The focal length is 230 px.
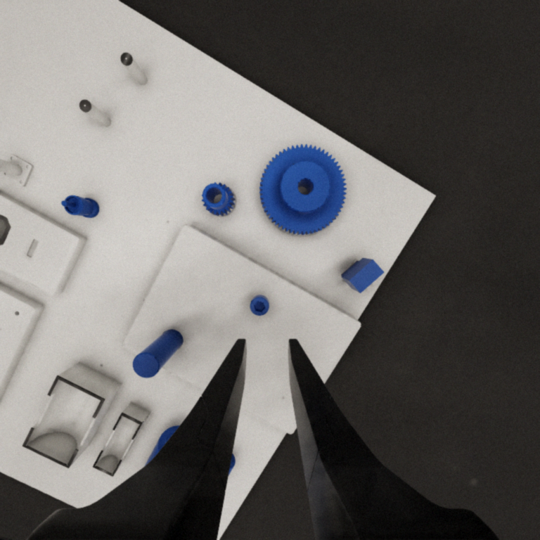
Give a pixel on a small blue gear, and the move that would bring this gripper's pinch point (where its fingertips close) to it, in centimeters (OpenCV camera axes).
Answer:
[226, 195], offset (-2.8, -9.0, 3.6)

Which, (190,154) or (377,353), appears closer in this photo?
(190,154)

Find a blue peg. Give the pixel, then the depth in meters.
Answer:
(166,344), 0.150 meters

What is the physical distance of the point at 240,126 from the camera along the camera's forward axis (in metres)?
0.167

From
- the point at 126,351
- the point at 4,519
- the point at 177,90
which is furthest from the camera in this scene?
the point at 4,519

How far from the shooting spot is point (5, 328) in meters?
0.174

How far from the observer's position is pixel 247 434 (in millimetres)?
194

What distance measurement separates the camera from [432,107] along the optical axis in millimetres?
173

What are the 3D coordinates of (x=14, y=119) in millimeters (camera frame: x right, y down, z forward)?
(-188, -110, 166)

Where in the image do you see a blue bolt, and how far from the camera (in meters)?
(258,302), 0.157 meters

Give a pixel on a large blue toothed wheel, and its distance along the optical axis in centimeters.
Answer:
(328,202), 16.3 centimeters

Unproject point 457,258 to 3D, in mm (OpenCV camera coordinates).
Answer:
(154, -10, 186)

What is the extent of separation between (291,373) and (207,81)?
0.201 m

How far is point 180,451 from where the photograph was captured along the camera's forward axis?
0.216 feet

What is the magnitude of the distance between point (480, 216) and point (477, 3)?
0.154 metres

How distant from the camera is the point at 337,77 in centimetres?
17.1

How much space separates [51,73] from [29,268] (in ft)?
0.468

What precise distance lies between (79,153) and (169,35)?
0.107 metres

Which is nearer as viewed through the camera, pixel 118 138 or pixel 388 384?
pixel 118 138

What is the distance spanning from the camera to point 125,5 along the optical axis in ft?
0.518

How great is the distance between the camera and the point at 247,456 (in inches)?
7.74
